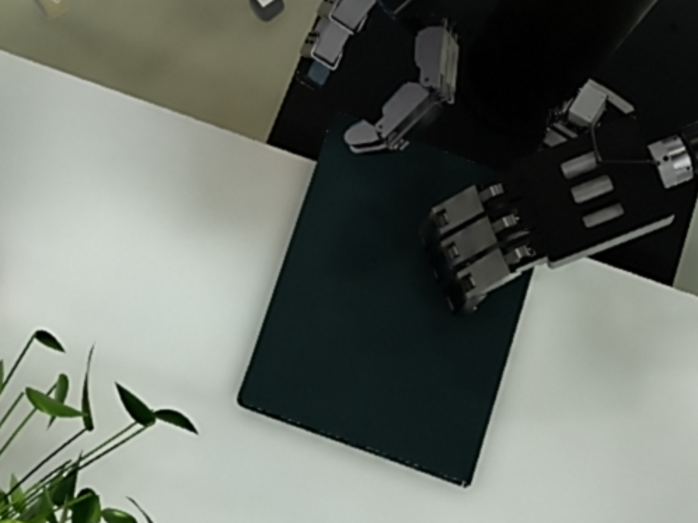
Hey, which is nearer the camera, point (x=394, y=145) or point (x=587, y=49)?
point (x=394, y=145)
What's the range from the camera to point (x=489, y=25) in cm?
186
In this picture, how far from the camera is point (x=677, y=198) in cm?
197
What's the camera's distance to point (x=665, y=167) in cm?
132
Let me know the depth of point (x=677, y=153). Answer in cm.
132
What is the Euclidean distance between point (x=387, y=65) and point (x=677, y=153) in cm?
69
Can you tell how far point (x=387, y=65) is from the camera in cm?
195
